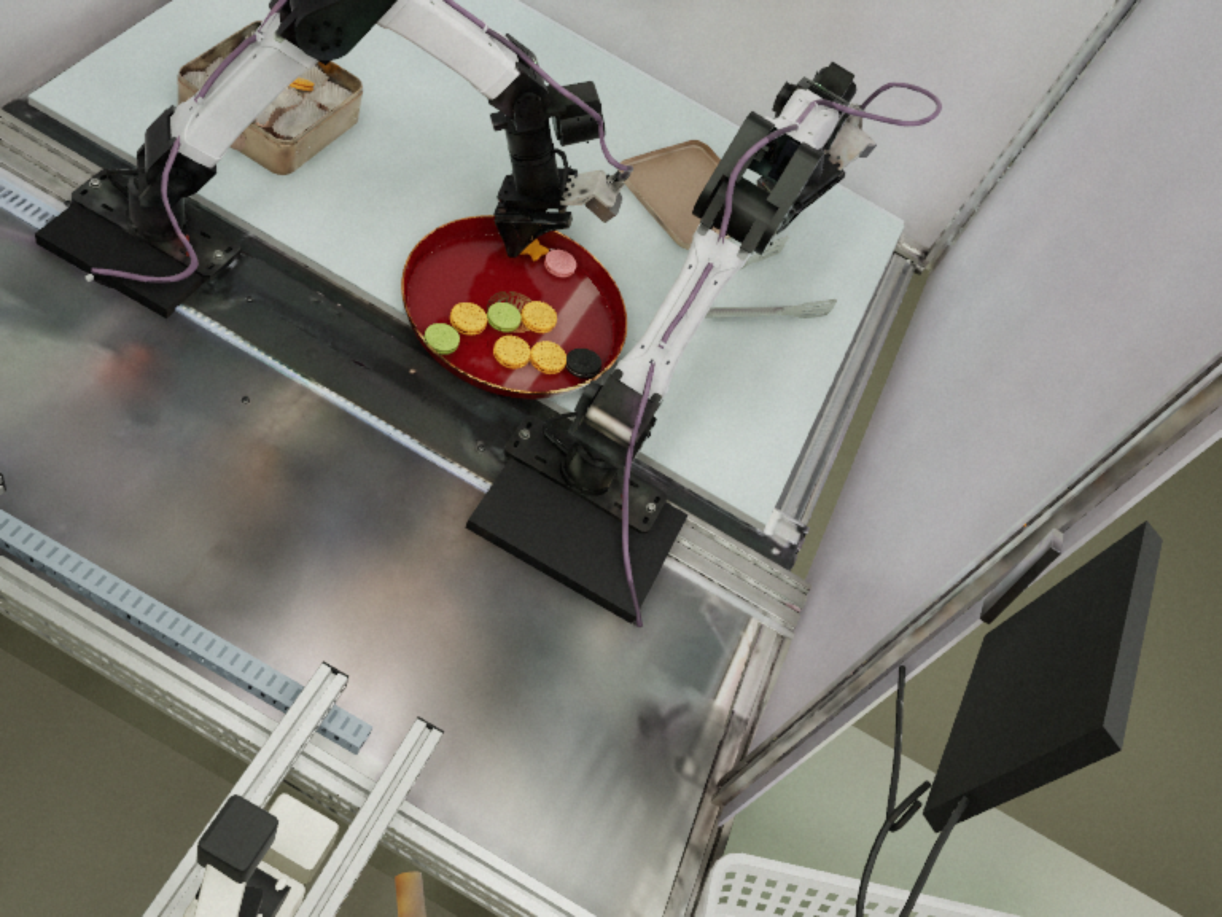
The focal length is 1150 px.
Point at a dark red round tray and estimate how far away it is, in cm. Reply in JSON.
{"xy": [449, 274], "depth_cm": 152.6}
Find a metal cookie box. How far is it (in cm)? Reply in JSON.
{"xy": [280, 158], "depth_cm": 151.4}
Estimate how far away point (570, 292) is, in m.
1.575
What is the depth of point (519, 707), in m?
1.226
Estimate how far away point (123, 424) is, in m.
1.269
